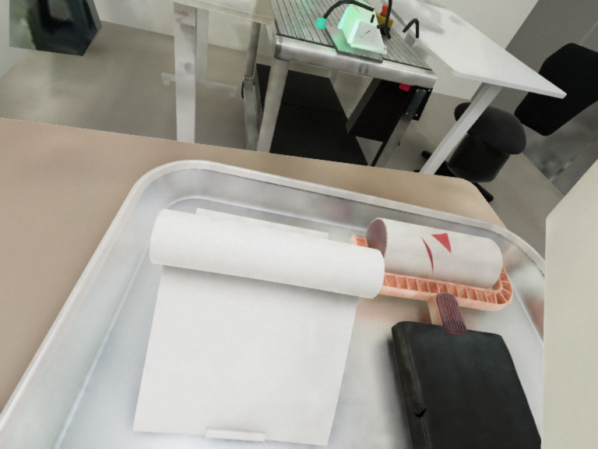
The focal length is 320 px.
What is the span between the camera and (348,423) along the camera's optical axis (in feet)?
0.61

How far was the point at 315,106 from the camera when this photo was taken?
1822 millimetres

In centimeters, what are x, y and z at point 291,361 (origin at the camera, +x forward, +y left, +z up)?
(16.6, 0.4, -7.2)

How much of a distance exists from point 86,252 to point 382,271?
197 mm

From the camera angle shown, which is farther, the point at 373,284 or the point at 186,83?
the point at 186,83

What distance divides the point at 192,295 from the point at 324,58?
43.70 inches

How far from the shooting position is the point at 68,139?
11.21 inches

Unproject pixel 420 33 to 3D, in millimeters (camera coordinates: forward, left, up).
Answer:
(1510, -576, 906)

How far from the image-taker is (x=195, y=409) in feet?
0.53

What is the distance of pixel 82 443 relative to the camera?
0.15 meters

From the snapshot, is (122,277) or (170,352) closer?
(170,352)

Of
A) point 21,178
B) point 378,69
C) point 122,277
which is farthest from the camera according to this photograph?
point 378,69

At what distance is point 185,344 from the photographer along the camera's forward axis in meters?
0.16

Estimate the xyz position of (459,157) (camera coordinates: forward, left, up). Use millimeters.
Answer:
(1740, -877, 365)

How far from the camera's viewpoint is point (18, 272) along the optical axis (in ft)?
0.65

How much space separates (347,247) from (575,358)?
0.397 feet

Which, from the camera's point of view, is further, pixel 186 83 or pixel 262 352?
pixel 186 83

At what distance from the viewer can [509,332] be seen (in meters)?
0.26

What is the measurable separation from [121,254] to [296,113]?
162.8 cm

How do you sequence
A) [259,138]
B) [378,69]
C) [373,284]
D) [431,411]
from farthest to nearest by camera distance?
[259,138] → [378,69] → [431,411] → [373,284]

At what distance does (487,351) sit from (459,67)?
1376 mm

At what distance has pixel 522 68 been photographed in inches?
59.49

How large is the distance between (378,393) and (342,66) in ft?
3.70
